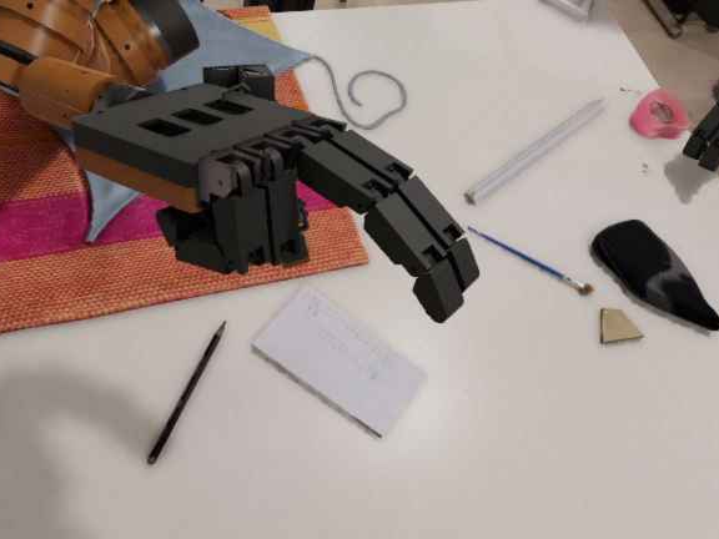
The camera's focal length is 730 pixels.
What distance is there between the white notebook near (331, 337) and pixel (511, 156)? about 42.0 centimetres
how far away is the grey ruler near (522, 162) from the camera in this shot about 106.1 centimetres
What's the z-distance of the pink tape roll near (662, 102) from the camera? about 117.8 centimetres
How far away does the tan trapezoid block near (621, 325) sit from the point where this was shot? about 96.1 centimetres
what is distance of the black pencil near (191, 383) to the camera about 78.5 centimetres
Depth to the blue paintbrush near (587, 287), please. about 98.0 centimetres
